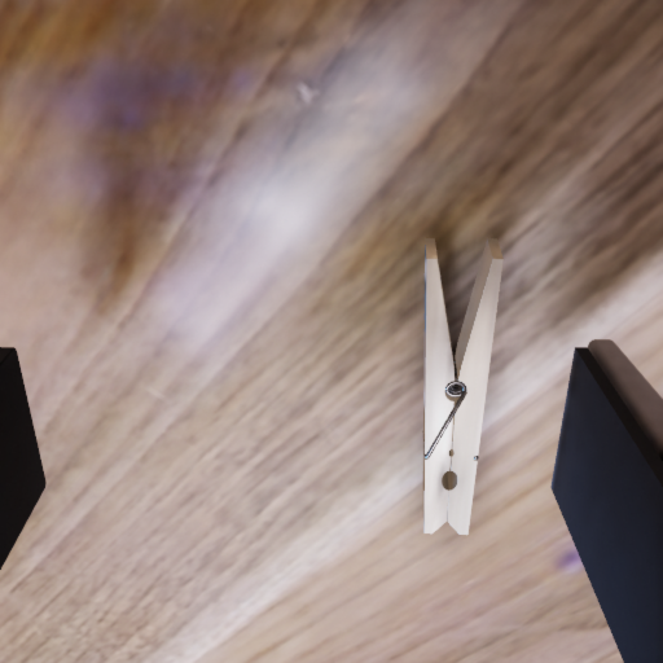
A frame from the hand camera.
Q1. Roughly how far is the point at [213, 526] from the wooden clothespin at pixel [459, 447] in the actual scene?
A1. 2.8 inches.

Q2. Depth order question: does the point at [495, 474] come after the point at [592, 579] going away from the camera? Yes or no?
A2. Yes.

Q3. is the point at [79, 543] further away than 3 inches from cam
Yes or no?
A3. Yes.

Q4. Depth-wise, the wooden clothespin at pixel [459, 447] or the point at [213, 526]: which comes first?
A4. The wooden clothespin at pixel [459, 447].

